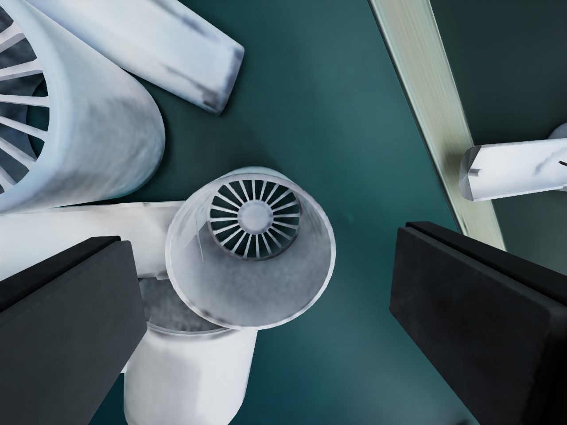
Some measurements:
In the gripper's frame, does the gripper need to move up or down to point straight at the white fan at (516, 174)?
up
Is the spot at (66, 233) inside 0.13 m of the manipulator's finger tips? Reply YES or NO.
YES
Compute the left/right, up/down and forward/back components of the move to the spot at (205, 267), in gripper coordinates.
left 0.028 m, down 0.016 m, forward 0.039 m
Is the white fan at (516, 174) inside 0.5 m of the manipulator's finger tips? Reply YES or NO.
YES
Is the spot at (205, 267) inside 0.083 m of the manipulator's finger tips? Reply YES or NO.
YES
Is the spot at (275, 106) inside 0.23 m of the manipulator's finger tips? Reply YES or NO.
YES
